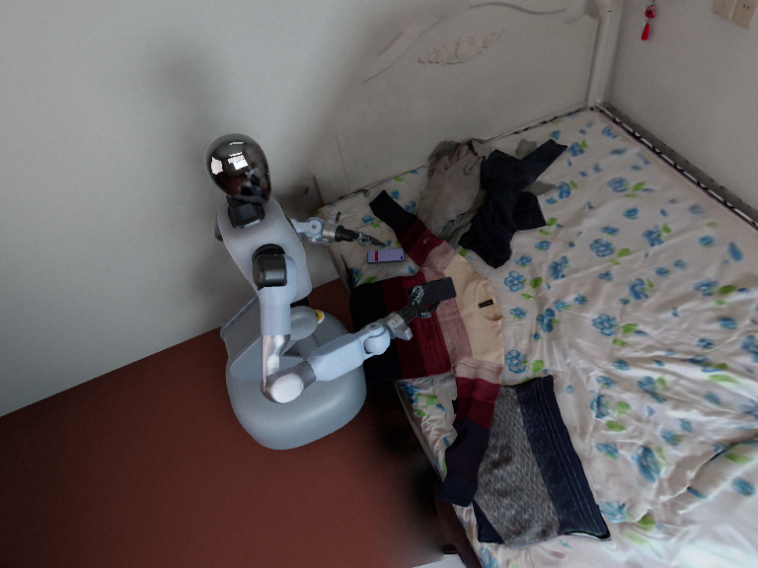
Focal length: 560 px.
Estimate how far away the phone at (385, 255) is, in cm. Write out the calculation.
Physical size ≈ 15.8 cm
Opposite edges: (367, 257), (404, 254)
Size in pixels = √((404 − 367)² + (257 − 254)²) = 37 px
Depth = focal length × physical size / size in pixels = 560 × 15.8 / 37 = 239.1 cm
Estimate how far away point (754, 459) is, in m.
1.60
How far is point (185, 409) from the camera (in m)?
2.57
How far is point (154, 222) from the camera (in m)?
2.33
